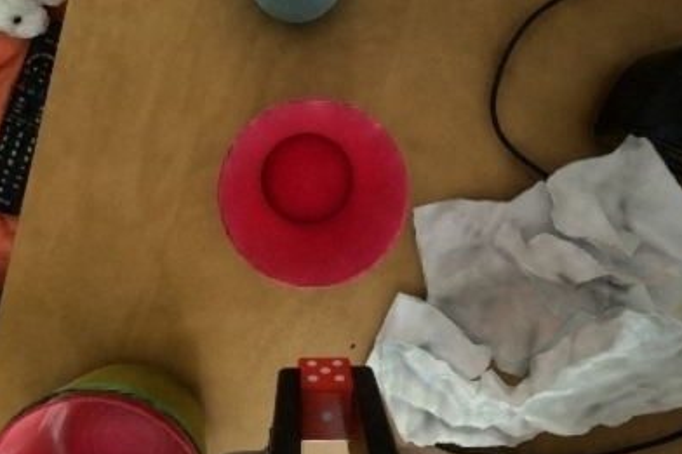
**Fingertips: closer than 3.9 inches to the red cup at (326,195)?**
no

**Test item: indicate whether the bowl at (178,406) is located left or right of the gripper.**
left

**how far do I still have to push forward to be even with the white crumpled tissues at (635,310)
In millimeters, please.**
roughly 55 millimeters

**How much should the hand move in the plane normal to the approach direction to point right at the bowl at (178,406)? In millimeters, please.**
76 millimeters to the left and 75 millimeters down

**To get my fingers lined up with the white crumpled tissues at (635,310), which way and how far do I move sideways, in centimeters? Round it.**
13 centimeters to the right

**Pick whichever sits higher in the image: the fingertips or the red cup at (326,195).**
the red cup at (326,195)

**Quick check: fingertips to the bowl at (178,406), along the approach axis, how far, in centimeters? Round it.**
roughly 10 centimeters

